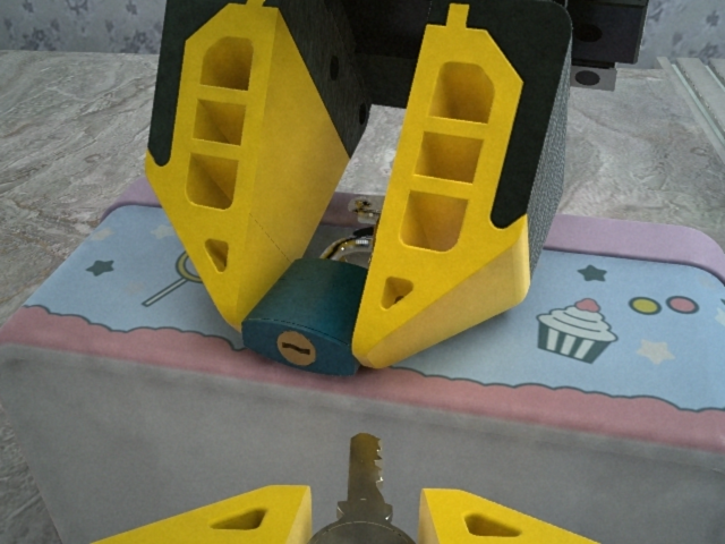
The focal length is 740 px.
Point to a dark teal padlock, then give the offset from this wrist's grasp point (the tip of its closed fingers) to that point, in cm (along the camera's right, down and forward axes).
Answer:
[301,309], offset (-1.2, -2.4, 5.2)

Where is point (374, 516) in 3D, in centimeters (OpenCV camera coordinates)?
(0.2, 3.1, 9.4)

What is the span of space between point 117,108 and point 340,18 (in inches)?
19.47

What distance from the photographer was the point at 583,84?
7.30 inches

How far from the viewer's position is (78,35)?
78.8 cm

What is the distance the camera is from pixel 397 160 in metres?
0.14

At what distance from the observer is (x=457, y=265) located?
13.1 centimetres

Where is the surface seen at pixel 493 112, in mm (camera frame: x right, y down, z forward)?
(23, -28, 129)

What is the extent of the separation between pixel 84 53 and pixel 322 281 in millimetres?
685

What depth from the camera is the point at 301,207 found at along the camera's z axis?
168mm

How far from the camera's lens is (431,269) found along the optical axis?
0.13 meters

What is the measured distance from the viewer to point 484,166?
0.13m

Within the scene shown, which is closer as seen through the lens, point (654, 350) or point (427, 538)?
point (427, 538)

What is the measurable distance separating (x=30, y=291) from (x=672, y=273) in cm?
33.5

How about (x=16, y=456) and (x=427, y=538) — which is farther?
(x=16, y=456)

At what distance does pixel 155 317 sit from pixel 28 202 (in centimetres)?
36.4

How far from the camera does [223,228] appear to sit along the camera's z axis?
0.15 metres

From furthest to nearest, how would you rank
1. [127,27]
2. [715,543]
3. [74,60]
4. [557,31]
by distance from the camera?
[127,27]
[74,60]
[715,543]
[557,31]
